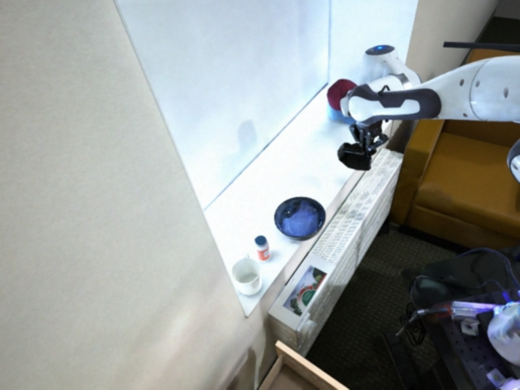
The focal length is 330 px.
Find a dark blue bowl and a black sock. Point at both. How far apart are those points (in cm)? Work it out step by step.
Dark blue bowl: at (308, 221), depth ≈ 124.1 cm
Black sock: at (355, 158), depth ≈ 116.0 cm
Difference in the image plane ≈ 27.3 cm
Depth difference = 124.1 - 116.0 = 8.1 cm
Distance = √(difference in the image plane² + depth difference²) = √(27.3² + 8.1²) = 28.5 cm
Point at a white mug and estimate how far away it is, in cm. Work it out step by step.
Location: (244, 273)
Opposite edges: (235, 262), (260, 288)
Apparent size = √((260 - 235)² + (288 - 262)²) = 36 px
Real size ≈ 11.7 cm
Depth = focal length × real size / apparent size = 330 × 11.7 / 36 = 107.2 cm
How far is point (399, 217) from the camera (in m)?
1.930
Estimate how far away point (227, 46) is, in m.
1.069
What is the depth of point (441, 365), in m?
1.079
